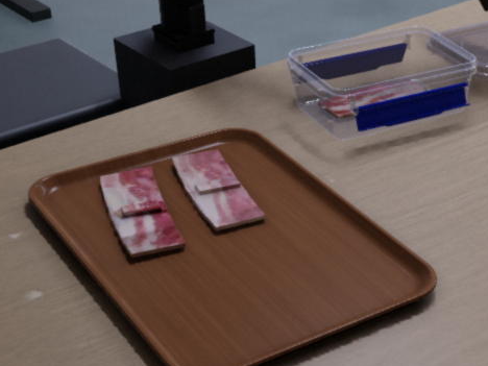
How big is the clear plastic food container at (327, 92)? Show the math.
Actual size: about 22.3 cm
Edges: (296, 99), (477, 64)
Apparent size = sqrt((477 - 296)^2 + (99 - 64)^2) = 184 px
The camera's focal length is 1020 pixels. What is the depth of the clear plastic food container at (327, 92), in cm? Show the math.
Depth = focal length * actual size / apparent size = 1020 * 22.3 / 184 = 123.6 cm
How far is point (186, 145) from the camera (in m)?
1.147
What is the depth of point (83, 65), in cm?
155.4
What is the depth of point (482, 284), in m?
0.967
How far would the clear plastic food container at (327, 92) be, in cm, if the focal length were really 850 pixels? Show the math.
Depth = focal length * actual size / apparent size = 850 * 22.3 / 184 = 103.0 cm
